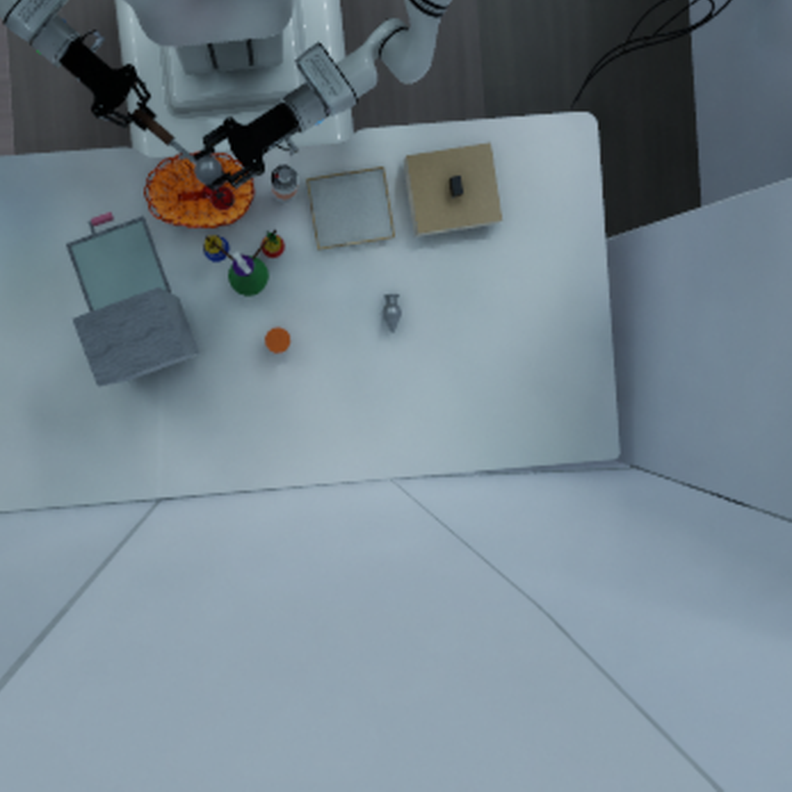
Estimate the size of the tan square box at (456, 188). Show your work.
Actual span ~ 14.7 cm
Opposite edges: (408, 196), (497, 182)
Apparent span = sqrt((497 - 408)**2 + (196 - 182)**2) = 90 px
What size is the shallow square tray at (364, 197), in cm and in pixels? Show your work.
Actual span ~ 13.2 cm
Opposite edges: (312, 214), (390, 202)
Apparent span = sqrt((390 - 312)**2 + (214 - 202)**2) = 79 px
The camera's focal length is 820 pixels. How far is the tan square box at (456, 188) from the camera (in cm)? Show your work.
Distance = focal length * actual span / apparent span = 820 * 14.7 / 90 = 133.9 cm
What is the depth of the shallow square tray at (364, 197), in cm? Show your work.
Distance = focal length * actual span / apparent span = 820 * 13.2 / 79 = 137.0 cm
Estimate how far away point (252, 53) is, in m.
1.67
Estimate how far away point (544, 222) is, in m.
1.39
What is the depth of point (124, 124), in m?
1.19
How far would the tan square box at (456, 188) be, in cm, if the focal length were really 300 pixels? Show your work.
Distance = focal length * actual span / apparent span = 300 * 14.7 / 90 = 49.0 cm
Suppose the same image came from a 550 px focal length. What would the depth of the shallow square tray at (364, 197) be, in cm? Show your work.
Distance = focal length * actual span / apparent span = 550 * 13.2 / 79 = 91.9 cm
